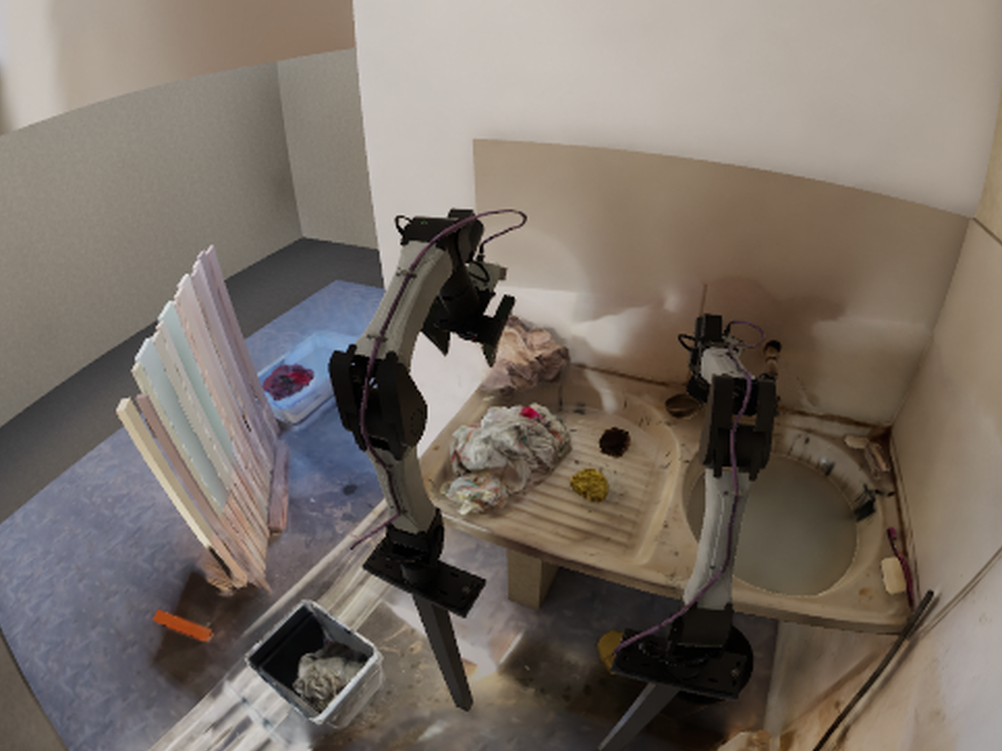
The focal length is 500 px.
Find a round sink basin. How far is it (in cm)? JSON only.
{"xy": [870, 496], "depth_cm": 83.2}
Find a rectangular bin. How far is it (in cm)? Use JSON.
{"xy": [301, 627], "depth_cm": 125.7}
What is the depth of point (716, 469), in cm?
58.6
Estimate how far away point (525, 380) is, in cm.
120.2
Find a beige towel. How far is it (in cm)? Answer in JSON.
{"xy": [515, 366], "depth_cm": 121.0}
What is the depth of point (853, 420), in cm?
97.1
